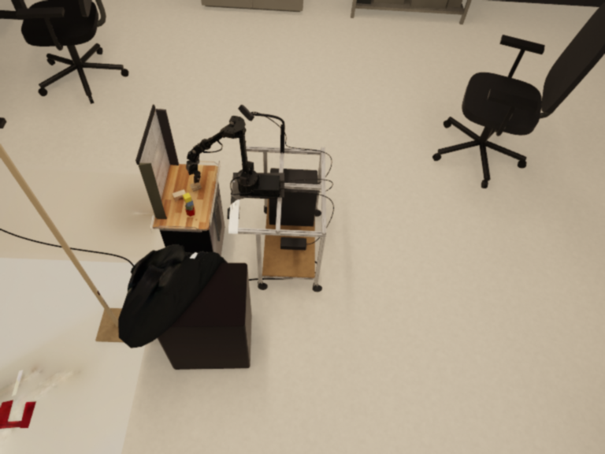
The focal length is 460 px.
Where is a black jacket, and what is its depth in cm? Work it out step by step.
Pixel: (154, 277)
Edge pixels: (119, 335), (190, 253)
Size in the image = sqrt((190 - 119)^2 + (335 - 253)^2) = 108 px
Physical size: about 43.4 cm
Depth = focal length * physical size / size in the image = 460 * 43.4 / 108 = 184.9 cm
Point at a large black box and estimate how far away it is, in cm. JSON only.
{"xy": [213, 335], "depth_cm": 194.0}
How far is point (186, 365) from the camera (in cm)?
223.0
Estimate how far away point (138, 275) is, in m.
1.957
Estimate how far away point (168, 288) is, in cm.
191.8
